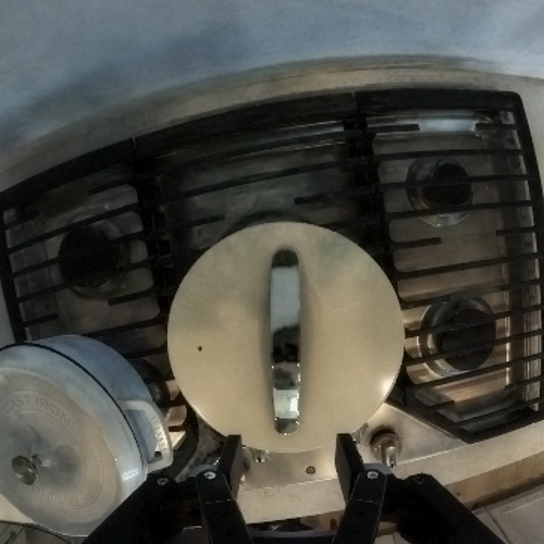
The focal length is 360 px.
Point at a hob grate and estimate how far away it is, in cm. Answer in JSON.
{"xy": [432, 97], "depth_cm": 35.9}
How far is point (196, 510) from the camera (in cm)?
13.0
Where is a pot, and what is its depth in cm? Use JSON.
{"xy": [106, 369], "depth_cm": 35.1}
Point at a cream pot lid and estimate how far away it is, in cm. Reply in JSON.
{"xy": [281, 363], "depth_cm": 27.0}
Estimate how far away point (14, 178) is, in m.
0.415
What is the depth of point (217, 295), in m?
0.289
